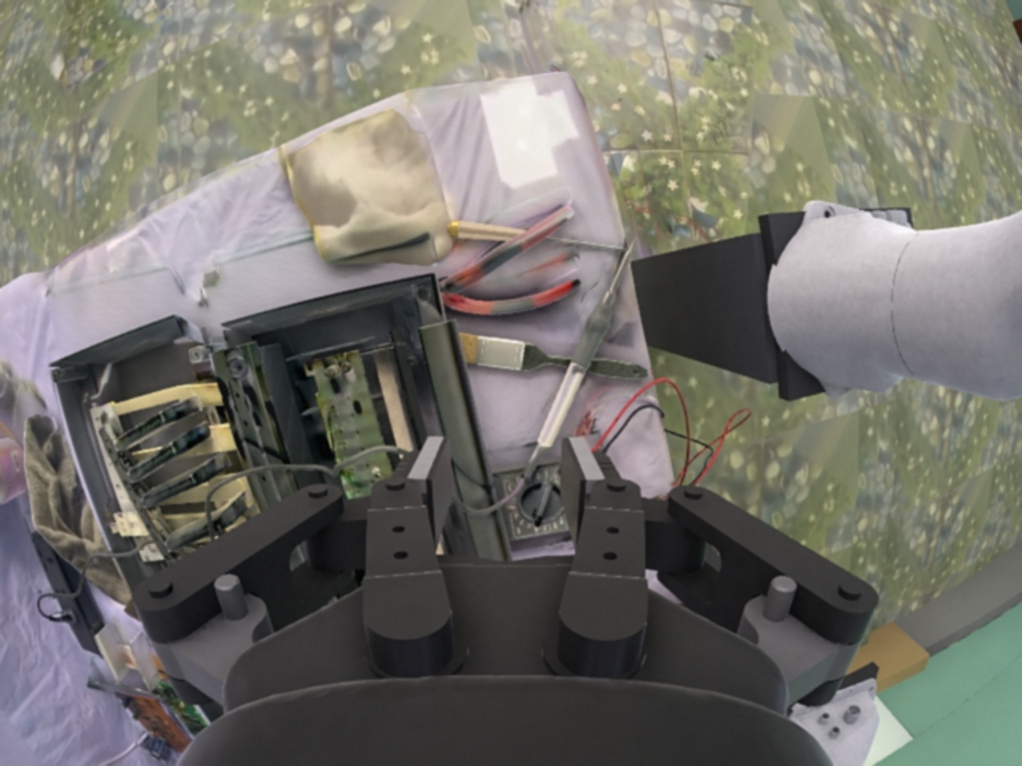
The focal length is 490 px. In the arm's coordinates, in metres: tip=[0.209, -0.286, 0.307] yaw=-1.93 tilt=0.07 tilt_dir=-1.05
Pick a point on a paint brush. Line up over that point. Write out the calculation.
Paint brush: pixel (528, 359)
Going straight down, the gripper lands at: (493, 367)
Offset right in the picture: about 0.028 m
Offset up in the picture: about 0.007 m
Picture right, in the arm's axes = (cos(yaw), sin(yaw)) = (cos(-1.93), sin(-1.93)) = (-0.352, -0.936)
Picture up, in the arm's axes = (-sin(yaw), cos(yaw)) = (0.936, -0.352)
Move = offset right * picture right + offset up * picture up = 0.028 * (-0.352, -0.936) + 0.007 * (0.936, -0.352) = (-0.003, -0.029) m
Goal = tip + move = (0.209, -0.286) + (-0.003, -0.029) = (0.206, -0.315) m
Distance to move = sqrt((-0.003)^2 + (-0.029)^2) = 0.029 m
Already lined up (within 0.02 m)? 0.029 >= 0.02, so no
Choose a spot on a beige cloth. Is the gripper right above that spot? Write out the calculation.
Beige cloth: pixel (378, 174)
Going straight down, the gripper lands at: (493, 367)
Offset right in the picture: about -0.089 m
Offset up in the picture: about 0.156 m
Picture right, in the arm's axes = (cos(yaw), sin(yaw)) = (cos(-1.93), sin(-1.93)) = (-0.352, -0.936)
Picture up, in the arm's axes = (-sin(yaw), cos(yaw)) = (0.936, -0.352)
Move = offset right * picture right + offset up * picture up = -0.089 * (-0.352, -0.936) + 0.156 * (0.936, -0.352) = (0.177, 0.028) m
Goal = tip + move = (0.209, -0.286) + (0.177, 0.028) = (0.386, -0.258) m
Distance to move = sqrt(0.177^2 + 0.028^2) = 0.179 m
Lined up (within 0.02 m)? 0.179 >= 0.02, so no
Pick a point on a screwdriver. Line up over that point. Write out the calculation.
Screwdriver: pixel (459, 232)
Going straight down, the gripper lands at: (493, 367)
Offset right in the picture: about -0.026 m
Offset up in the picture: about 0.108 m
Picture right, in the arm's axes = (cos(yaw), sin(yaw)) = (cos(-1.93), sin(-1.93)) = (-0.352, -0.936)
Picture up, in the arm's axes = (-sin(yaw), cos(yaw)) = (0.936, -0.352)
Move = offset right * picture right + offset up * picture up = -0.026 * (-0.352, -0.936) + 0.108 * (0.936, -0.352) = (0.110, -0.014) m
Goal = tip + move = (0.209, -0.286) + (0.110, -0.014) = (0.319, -0.300) m
Distance to move = sqrt(0.110^2 + (-0.014)^2) = 0.111 m
Already lined up (within 0.02 m)? 0.111 >= 0.02, so no
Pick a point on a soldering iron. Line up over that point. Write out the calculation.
Soldering iron: pixel (599, 322)
Going straight down, the gripper lands at: (493, 367)
Offset right in the picture: about 0.082 m
Offset up in the picture: about 0.038 m
Picture right, in the arm's axes = (cos(yaw), sin(yaw)) = (cos(-1.93), sin(-1.93)) = (-0.352, -0.936)
Picture up, in the arm's axes = (-sin(yaw), cos(yaw)) = (0.936, -0.352)
Move = offset right * picture right + offset up * picture up = 0.082 * (-0.352, -0.936) + 0.038 * (0.936, -0.352) = (0.007, -0.090) m
Goal = tip + move = (0.209, -0.286) + (0.007, -0.090) = (0.216, -0.376) m
Distance to move = sqrt(0.007^2 + (-0.090)^2) = 0.090 m
Already lined up (within 0.02 m)? 0.090 >= 0.02, so no
